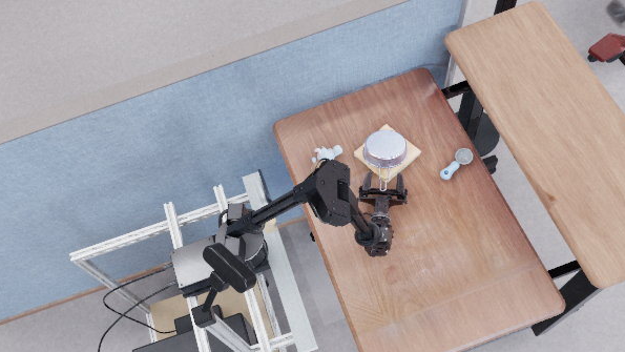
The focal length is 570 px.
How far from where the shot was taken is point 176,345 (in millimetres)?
1319

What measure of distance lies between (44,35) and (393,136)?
183.9 centimetres

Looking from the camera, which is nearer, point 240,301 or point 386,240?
point 386,240

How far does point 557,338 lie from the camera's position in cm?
167.7

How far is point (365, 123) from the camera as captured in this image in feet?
4.390

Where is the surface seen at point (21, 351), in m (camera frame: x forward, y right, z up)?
(1.815, -0.966, -0.582)

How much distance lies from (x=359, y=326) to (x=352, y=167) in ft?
1.169

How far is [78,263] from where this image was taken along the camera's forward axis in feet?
4.210

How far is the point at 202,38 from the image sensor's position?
2337 millimetres

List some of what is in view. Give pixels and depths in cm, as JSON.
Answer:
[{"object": "silver metal vessel", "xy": [387, 152], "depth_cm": 123.8}]

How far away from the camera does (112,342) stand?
1.800m

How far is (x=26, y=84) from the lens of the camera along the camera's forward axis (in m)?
2.329

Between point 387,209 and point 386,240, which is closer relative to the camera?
point 386,240

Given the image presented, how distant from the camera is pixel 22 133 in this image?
3.755ft

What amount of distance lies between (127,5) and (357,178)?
1.652 m

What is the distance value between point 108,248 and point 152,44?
129.9cm

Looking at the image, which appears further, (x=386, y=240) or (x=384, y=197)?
(x=384, y=197)

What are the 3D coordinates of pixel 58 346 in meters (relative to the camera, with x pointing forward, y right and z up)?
(1.811, -0.838, -0.561)
